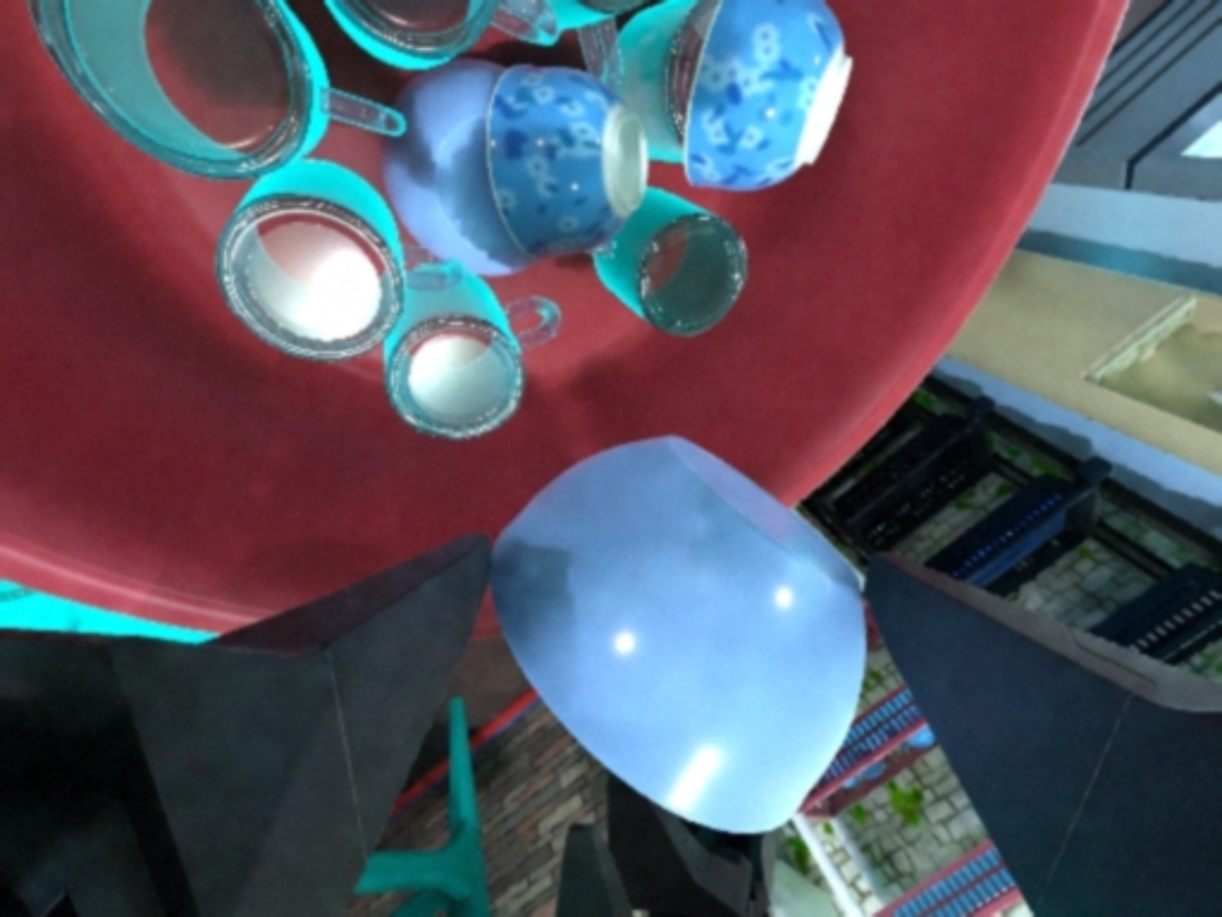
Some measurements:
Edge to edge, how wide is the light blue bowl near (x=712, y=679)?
7.8 centimeters.

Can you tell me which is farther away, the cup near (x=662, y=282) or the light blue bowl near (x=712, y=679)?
The cup.

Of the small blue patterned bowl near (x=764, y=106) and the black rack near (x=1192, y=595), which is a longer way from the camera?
The black rack.

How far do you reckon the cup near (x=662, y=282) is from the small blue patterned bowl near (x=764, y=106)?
8.2 centimeters.

